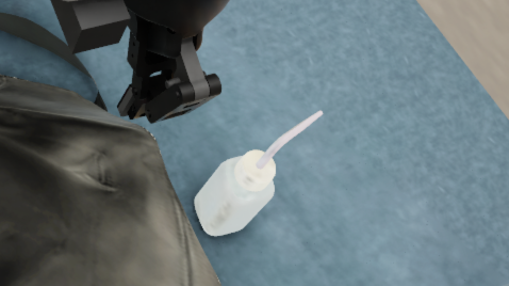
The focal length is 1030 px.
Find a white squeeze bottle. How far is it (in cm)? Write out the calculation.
Pixel: (239, 206)
Opposite edges: (208, 180), (252, 217)
Span in pixels = sqrt((252 - 208)^2 + (217 - 180)^2) = 57 px
Real span ≈ 5.1 cm
Depth = focal length * real span / span in pixels = 1030 * 5.1 / 57 = 92.2 cm
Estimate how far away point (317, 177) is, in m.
0.987
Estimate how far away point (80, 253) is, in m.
0.808
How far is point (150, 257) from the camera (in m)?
0.829
